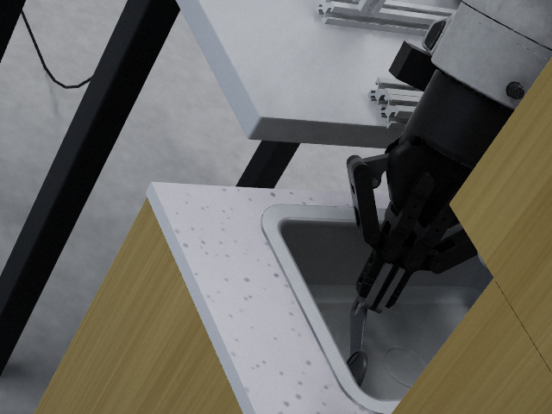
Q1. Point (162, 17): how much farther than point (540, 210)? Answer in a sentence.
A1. Relative to the camera, point (162, 17) is deeper than point (540, 210) by 62.9 centimeters.

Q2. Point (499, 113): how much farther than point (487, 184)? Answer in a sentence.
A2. Relative to the camera, point (499, 113) is deeper than point (487, 184) by 26.1 centimeters.

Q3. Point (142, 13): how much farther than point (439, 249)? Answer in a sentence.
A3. Relative to the camera, point (142, 13) is deeper than point (439, 249) by 25.3 centimeters.

